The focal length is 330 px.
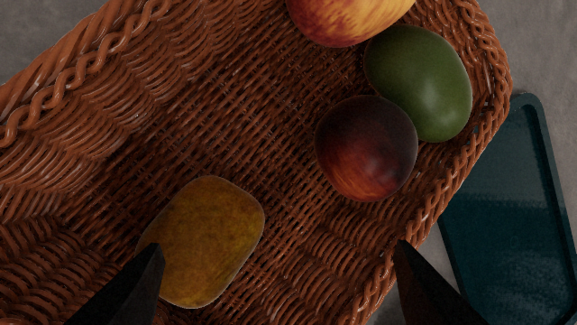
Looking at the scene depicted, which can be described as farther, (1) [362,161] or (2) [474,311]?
(1) [362,161]

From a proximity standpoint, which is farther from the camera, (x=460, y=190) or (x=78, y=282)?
(x=460, y=190)

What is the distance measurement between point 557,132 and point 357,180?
31.1cm

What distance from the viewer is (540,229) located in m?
0.35

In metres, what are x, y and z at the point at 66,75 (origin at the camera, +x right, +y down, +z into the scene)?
(-0.083, -0.032, 0.122)

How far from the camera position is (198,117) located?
196 millimetres

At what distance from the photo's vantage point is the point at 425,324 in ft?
0.30

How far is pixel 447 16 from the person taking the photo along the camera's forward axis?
21.1 cm

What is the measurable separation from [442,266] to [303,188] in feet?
0.52

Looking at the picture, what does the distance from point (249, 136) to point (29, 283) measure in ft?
0.42

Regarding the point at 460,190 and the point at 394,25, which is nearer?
the point at 394,25

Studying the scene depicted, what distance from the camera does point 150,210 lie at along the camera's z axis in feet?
0.62

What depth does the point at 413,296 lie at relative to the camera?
0.315 feet

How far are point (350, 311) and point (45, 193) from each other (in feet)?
0.54

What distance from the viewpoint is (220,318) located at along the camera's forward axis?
0.21 metres

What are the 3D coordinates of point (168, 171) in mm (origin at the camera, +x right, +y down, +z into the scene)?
(-70, 5, 191)

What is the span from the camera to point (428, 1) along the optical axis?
210 mm
